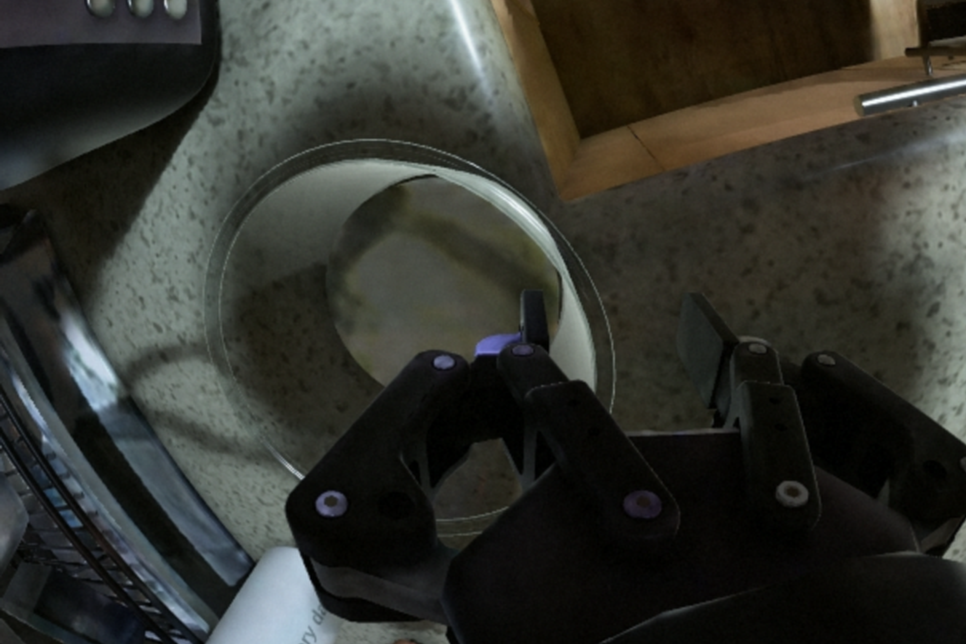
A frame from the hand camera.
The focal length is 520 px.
What's the fingertip-to-target distance if the target is the surface at column 965, row 246? Use cm. Round it.
Answer:
17 centimeters
What three-part shift, in the hand's frame, reaches the surface at column 688, row 208? Use cm. Round it.
Answer:
right by 3 centimeters, up by 3 centimeters, forward by 3 centimeters
How far to the side of the end effector does the surface at column 936, row 87 lie? Use cm. Round it.
Answer:
right by 20 centimeters
By how much should the gripper move forward to bring its tips level with the surface at column 936, row 87? Use cm. Round it.
Answer:
8 centimeters
